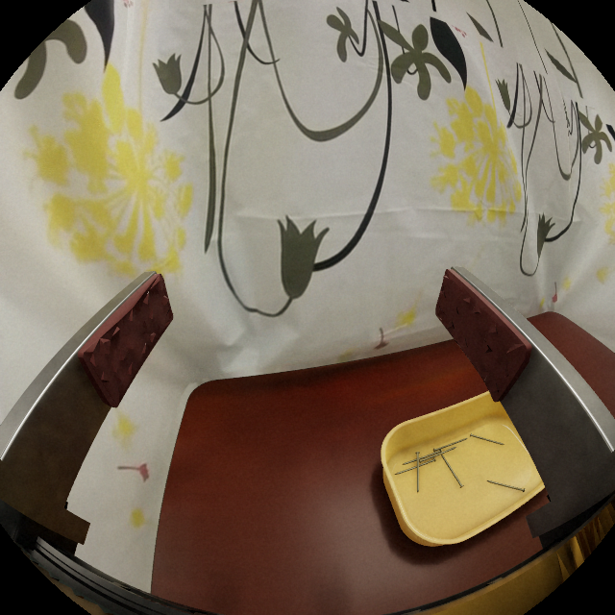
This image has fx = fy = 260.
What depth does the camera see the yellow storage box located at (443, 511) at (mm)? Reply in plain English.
The yellow storage box located at (443, 511) lies at roughly 206mm from the camera.
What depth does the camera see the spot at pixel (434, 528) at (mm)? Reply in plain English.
The spot at pixel (434, 528) lies at roughly 189mm from the camera.
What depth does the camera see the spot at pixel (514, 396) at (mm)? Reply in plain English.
The spot at pixel (514, 396) lies at roughly 42mm from the camera.
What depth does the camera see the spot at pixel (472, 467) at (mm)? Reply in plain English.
The spot at pixel (472, 467) lies at roughly 247mm from the camera.
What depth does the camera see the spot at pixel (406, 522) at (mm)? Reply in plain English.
The spot at pixel (406, 522) lies at roughly 168mm from the camera.
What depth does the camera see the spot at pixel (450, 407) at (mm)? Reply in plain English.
The spot at pixel (450, 407) lies at roughly 282mm from the camera.
